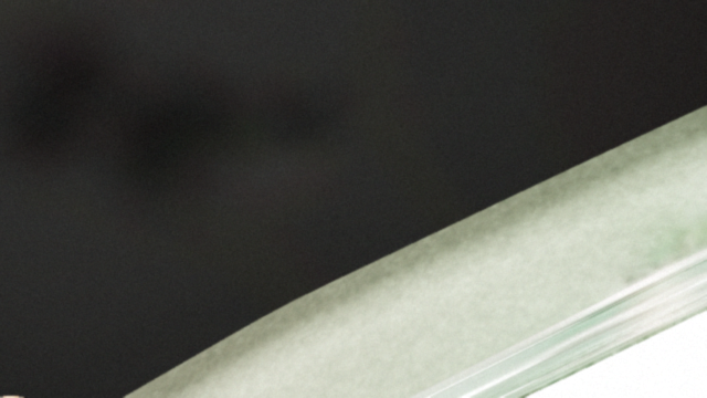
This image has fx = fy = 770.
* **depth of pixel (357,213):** 110.7 cm
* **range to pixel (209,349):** 146.7 cm
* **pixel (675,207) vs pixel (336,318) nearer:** Pixel (675,207)
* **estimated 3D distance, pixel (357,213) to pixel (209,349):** 52.8 cm
